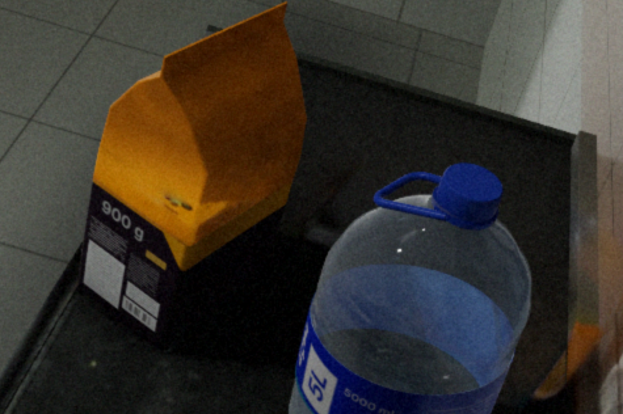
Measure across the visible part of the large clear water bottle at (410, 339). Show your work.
True size ≈ 16.6 cm
Opposite edges: (312, 299), (504, 378)
Size in the image = √((504 − 312)² + (378 − 299)²) = 208 px
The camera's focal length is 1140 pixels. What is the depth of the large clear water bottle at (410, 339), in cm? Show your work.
Distance = focal length × true size / size in the image = 1140 × 16.6 / 208 = 91.0 cm
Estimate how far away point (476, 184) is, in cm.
84.6
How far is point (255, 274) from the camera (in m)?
1.15
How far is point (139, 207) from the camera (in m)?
1.00
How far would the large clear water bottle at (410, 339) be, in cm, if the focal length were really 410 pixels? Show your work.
Distance = focal length × true size / size in the image = 410 × 16.6 / 208 = 32.7 cm
